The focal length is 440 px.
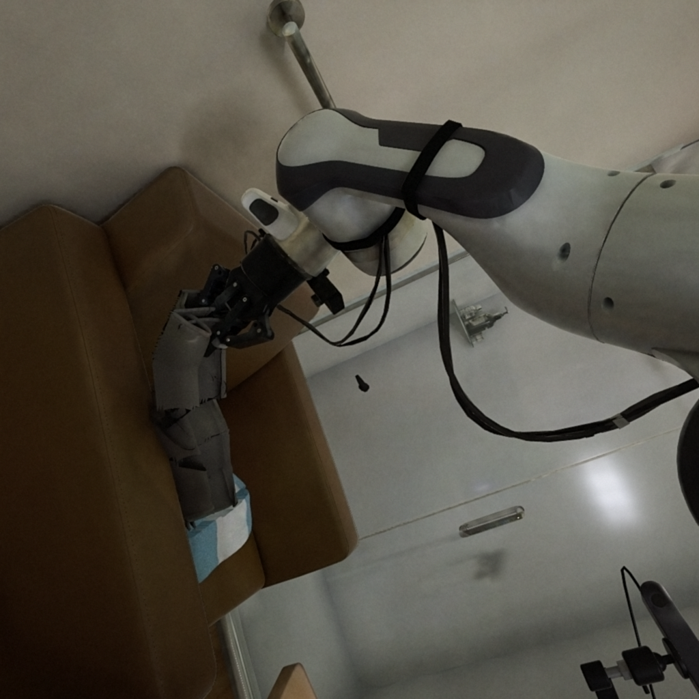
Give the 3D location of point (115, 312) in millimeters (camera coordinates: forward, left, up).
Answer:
(665, 353, 56)

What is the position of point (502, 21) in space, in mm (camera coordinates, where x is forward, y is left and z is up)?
(699, -243, 520)

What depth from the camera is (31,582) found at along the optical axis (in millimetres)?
550

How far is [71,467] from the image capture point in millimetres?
559

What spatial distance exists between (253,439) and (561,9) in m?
1.128

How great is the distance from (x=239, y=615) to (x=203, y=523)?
1.008 meters

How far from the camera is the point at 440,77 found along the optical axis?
762mm

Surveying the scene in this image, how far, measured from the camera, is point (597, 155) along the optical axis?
1.242 m

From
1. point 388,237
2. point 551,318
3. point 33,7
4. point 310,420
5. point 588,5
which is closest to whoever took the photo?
point 551,318

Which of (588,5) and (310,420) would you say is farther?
(310,420)

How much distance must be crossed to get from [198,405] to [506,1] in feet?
2.435

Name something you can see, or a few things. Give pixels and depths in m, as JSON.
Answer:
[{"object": "dark grey towel", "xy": [192, 446], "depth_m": 0.615}]

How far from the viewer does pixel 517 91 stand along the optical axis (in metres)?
0.865

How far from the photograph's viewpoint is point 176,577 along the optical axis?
558 millimetres

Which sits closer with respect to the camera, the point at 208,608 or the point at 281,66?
the point at 281,66

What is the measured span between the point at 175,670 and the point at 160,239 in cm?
58.8

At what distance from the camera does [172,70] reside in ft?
1.914

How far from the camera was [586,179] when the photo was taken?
0.273 metres
